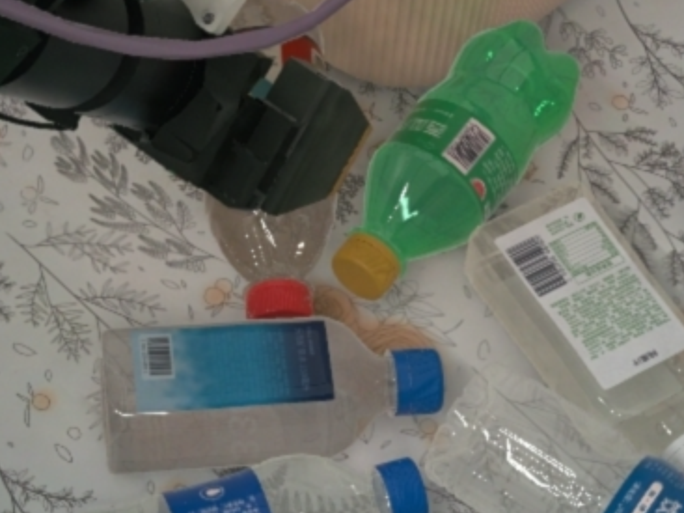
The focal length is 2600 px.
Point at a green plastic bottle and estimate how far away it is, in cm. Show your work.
Position in the image: (485, 96)
Opposite edges: (412, 108), (510, 190)
Apparent size = √((510 − 412)² + (190 − 108)²) = 128 px
Physical size ≈ 6.1 cm
Distance = focal length × physical size / apparent size = 2600 × 6.1 / 128 = 123.9 cm
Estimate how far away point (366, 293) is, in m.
1.209
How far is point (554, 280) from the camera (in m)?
1.200
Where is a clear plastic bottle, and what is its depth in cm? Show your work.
Position in the image: (645, 349)
Opposite edges: (540, 375), (659, 283)
Apparent size = √((659 − 540)² + (375 − 283)²) = 150 px
Physical size ≈ 6.9 cm
Distance = focal length × physical size / apparent size = 2600 × 6.9 / 150 = 119.6 cm
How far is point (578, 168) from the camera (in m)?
1.286
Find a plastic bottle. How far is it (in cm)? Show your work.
Position in the image: (183, 420)
Opposite edges: (100, 402), (409, 383)
Apparent size = √((409 − 100)² + (402 − 383)²) = 310 px
Physical size ≈ 13.9 cm
Distance = focal length × physical size / apparent size = 2600 × 13.9 / 310 = 116.6 cm
